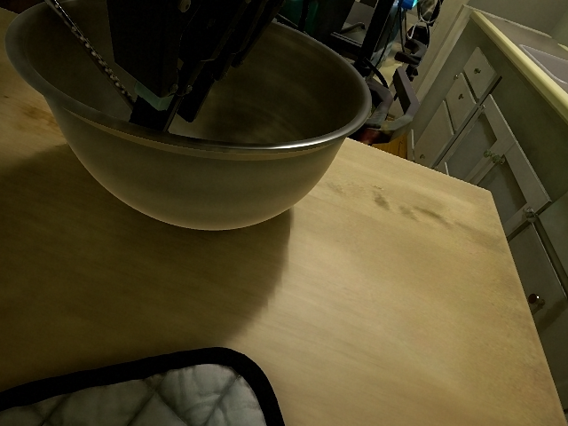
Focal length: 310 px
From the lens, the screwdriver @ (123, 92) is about 20.6 centimeters away.
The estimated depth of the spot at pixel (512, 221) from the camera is 89.0 centimeters.
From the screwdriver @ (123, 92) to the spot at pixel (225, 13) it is 10.0 centimeters.
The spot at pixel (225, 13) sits 14.6 centimeters from the camera.
